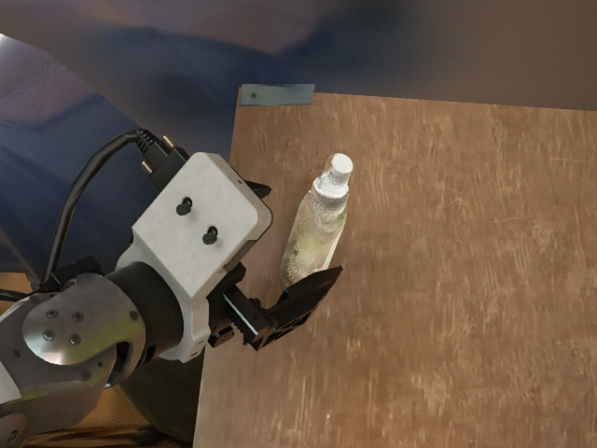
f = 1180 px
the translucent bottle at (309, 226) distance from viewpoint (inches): 26
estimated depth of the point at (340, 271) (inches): 26
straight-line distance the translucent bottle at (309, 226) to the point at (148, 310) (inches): 5
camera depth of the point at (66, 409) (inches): 22
